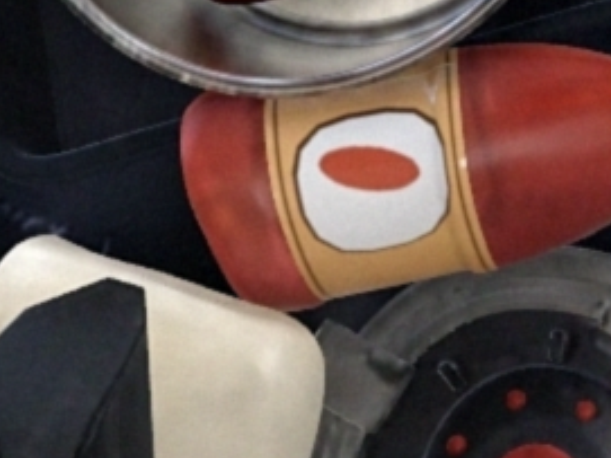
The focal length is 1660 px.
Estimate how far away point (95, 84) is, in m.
0.335
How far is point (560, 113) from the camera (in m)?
0.253
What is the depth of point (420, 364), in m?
0.275
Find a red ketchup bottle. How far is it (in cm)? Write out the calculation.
Pixel: (323, 197)
Endpoints: (496, 45), (534, 257)
Size in pixels = sqrt((534 - 496)^2 + (257 - 45)^2) = 215 px
Actual size ≈ 3.4 cm
Depth = focal length * actual size / size in pixels = 1660 * 3.4 / 215 = 26.3 cm
